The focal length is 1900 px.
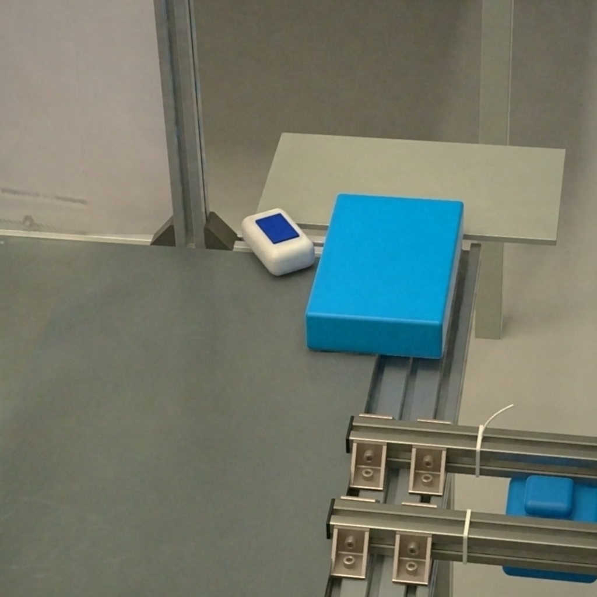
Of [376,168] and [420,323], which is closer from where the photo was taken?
[420,323]

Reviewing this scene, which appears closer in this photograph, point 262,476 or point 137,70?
point 262,476

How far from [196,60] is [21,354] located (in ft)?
1.04

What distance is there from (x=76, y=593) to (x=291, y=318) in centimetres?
38.4

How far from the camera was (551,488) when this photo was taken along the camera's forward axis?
1568mm

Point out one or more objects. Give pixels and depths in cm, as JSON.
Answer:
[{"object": "blue box", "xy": [416, 259], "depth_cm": 175.6}]

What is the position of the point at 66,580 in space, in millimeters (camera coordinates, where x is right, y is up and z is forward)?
(-183, -223, 1503)

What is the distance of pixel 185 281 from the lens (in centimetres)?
181.3

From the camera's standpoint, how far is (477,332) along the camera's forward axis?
115.49 inches

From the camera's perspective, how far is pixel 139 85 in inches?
70.27

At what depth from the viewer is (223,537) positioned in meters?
1.53

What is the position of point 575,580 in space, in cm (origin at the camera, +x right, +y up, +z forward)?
(22.9, -23.4, 157.1)

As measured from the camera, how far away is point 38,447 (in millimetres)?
1631

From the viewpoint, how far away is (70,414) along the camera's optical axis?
5.457 feet

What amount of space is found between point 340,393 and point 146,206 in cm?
31.8

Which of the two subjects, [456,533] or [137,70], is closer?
[456,533]

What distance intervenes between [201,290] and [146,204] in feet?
0.39

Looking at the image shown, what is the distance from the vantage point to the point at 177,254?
6.065 ft
